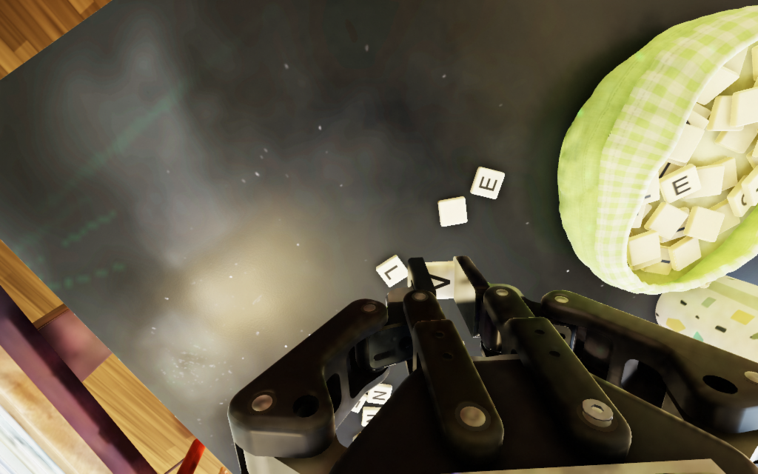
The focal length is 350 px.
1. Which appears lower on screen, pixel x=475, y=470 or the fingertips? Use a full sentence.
Pixel x=475, y=470 is lower in the image.
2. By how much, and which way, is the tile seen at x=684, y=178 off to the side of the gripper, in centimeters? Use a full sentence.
The horizontal offset in the image from the tool tip to the tile seen at x=684, y=178 is 15.2 cm right.
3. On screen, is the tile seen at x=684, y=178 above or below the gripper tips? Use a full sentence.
The tile seen at x=684, y=178 appears above the gripper tips in the camera image.
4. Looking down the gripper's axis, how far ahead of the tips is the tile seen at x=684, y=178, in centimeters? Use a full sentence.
Projected onto the approach axis, the distance from the fingertips to the tile seen at x=684, y=178 comes to 4.6 cm.
